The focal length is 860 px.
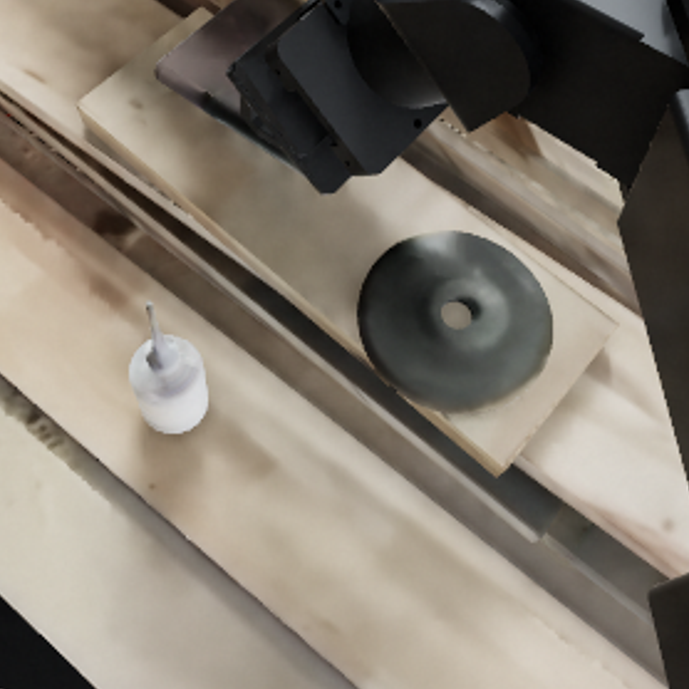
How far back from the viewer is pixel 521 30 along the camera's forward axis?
234 millimetres

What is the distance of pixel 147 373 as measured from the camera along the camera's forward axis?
452 mm

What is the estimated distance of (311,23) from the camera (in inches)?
12.20

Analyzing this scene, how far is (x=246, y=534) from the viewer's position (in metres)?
0.504

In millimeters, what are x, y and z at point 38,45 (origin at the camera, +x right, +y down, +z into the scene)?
(-194, -189, 522)

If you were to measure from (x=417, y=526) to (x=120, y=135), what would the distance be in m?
0.284

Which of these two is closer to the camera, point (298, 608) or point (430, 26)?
point (430, 26)

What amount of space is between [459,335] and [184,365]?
0.475ft

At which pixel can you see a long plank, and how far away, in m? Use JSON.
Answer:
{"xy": [68, 291], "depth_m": 0.543}

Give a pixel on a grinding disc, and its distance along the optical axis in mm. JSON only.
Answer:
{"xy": [491, 276], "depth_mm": 463}

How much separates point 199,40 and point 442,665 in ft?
1.170

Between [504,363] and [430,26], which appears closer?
[430,26]

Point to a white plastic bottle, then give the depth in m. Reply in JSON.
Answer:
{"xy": [174, 392], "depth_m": 0.455}

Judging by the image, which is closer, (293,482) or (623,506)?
(623,506)

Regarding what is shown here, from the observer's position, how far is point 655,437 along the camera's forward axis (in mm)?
468

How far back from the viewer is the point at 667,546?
451 mm

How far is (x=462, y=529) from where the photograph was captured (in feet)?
1.696

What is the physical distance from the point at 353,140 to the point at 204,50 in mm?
141

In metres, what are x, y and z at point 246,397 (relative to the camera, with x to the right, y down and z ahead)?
(-0.060, 0.031, 0.532)

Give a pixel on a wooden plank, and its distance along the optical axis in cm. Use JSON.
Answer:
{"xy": [211, 174], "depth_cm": 47.5}

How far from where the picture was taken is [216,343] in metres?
0.542
